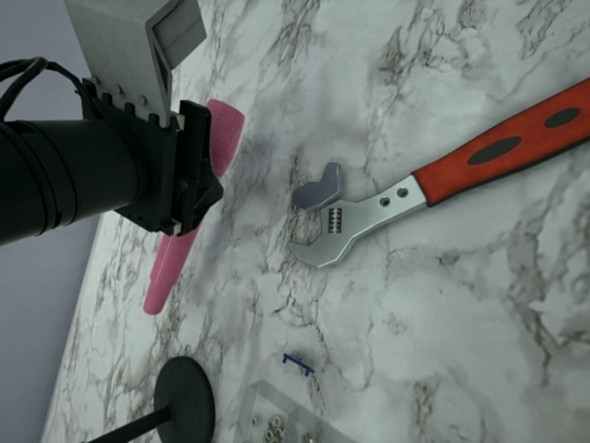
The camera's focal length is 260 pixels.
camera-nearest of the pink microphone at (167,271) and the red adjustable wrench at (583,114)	red adjustable wrench
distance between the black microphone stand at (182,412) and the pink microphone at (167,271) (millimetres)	164
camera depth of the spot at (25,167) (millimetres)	106
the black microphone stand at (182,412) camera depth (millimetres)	281
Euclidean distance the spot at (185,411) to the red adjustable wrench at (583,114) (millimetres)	413
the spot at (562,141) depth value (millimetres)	155
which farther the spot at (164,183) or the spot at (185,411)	spot at (185,411)
